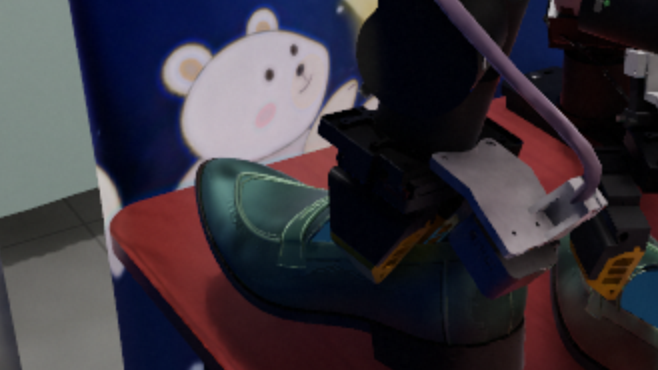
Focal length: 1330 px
(1) How far does pixel x=59, y=271 lie from the point of view of this shot?
(a) 2406 millimeters
(b) 5220 millimeters
(c) 11328 millimeters
(d) 1109 millimeters
Solution: (a)
(2) what depth is pixel x=611, y=149 at
(a) 774 millimeters
(b) 1530 millimeters
Solution: (a)
(3) what is distance of pixel x=571, y=213 to the camera
(a) 674 millimeters
(b) 136 millimeters
(c) 395 millimeters
(d) 232 millimeters
Solution: (a)
